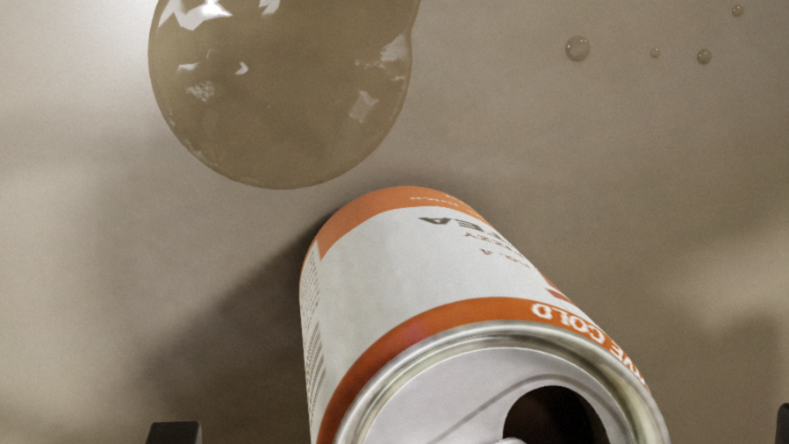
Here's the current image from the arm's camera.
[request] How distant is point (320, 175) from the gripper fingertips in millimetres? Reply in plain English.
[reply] Estimated at 128 mm.
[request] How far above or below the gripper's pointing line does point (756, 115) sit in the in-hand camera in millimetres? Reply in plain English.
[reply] Just 29 mm up.
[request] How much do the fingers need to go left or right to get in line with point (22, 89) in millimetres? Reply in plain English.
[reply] About 98 mm to the left.
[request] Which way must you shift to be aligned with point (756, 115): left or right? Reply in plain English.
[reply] Right, no doubt.
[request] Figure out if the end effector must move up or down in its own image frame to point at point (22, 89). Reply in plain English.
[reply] Camera frame says up.
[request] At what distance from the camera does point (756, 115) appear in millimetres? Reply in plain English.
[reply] I'd say 286 mm.
